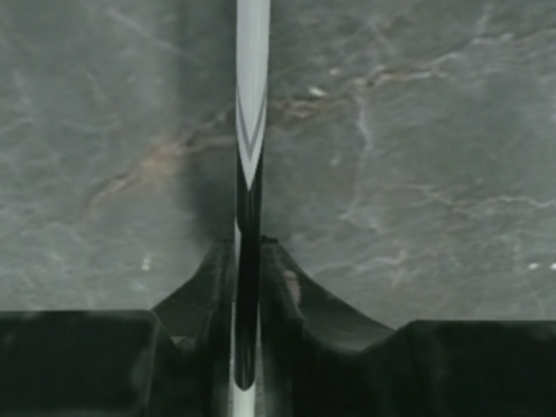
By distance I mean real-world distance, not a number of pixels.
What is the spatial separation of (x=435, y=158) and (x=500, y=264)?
0.05 metres

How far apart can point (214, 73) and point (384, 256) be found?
0.273 feet

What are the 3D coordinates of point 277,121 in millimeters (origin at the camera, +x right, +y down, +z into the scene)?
(0, -25, 144)

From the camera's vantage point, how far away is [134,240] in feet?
0.53

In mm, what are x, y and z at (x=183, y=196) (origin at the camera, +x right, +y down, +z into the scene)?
(-30, -4, 154)

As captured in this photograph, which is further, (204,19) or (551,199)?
(551,199)

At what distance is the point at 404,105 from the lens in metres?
0.14

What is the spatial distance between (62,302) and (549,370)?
166 millimetres

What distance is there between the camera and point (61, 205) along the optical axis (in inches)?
6.01

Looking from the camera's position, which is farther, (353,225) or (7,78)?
(353,225)

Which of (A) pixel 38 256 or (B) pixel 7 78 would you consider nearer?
(B) pixel 7 78

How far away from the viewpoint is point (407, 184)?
157 mm

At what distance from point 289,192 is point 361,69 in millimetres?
42

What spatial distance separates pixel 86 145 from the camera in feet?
0.47

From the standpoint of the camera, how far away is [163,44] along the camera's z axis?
131 mm

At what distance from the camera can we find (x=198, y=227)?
16.0 centimetres

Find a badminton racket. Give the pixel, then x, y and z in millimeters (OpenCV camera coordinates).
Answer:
(251, 14), at (-6, -40, 102)

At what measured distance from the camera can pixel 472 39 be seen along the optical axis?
13.7cm
